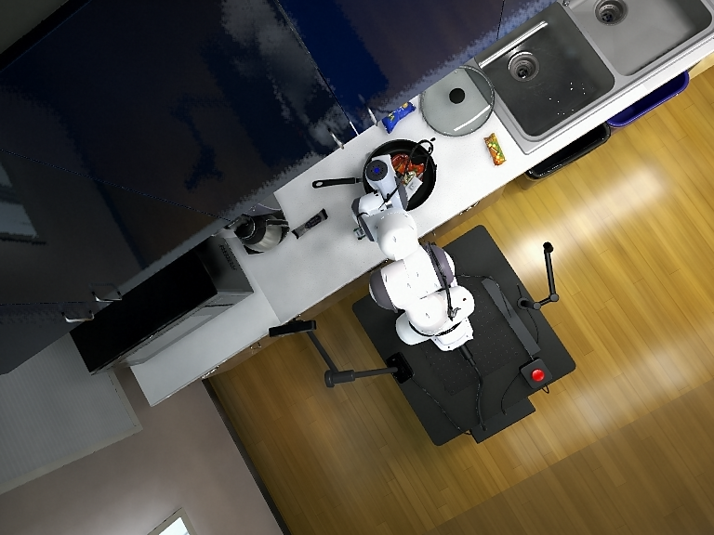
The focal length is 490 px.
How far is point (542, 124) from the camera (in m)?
1.927
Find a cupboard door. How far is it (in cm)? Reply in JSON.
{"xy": [100, 225], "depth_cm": 102.7}
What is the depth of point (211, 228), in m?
1.378
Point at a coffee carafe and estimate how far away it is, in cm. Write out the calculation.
Pixel: (262, 232)
Edge pixels: (254, 249), (271, 215)
Apparent span = √((271 - 254)² + (249 - 215)²) = 38 px
Physical span ≈ 15.1 cm
Distance from the camera = focal length × physical span / apparent span = 490 × 15.1 / 38 = 194.7 cm
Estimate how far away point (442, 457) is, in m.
2.658
